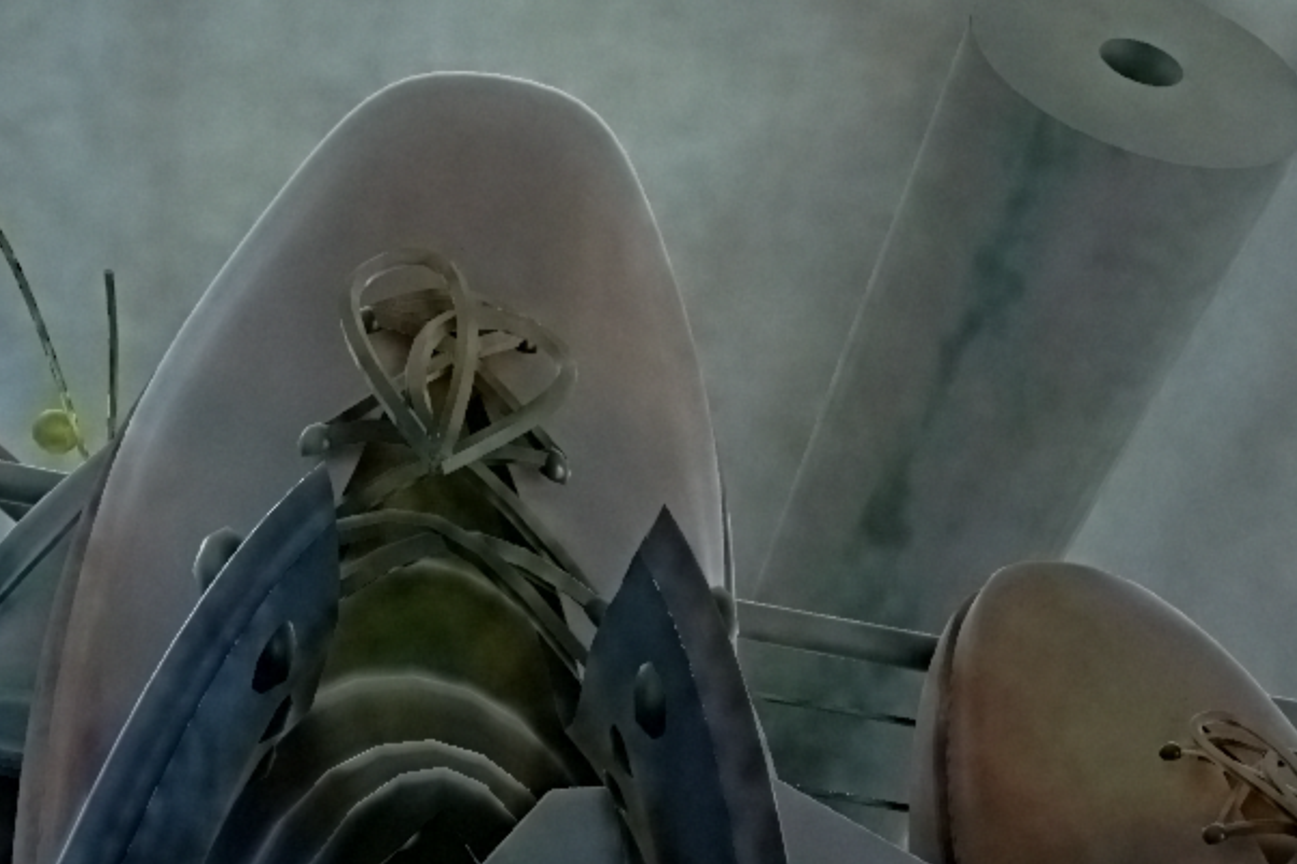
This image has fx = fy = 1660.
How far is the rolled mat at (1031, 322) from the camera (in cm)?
58.2
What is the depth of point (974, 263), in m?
0.563
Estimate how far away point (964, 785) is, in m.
0.404
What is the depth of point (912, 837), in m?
0.423
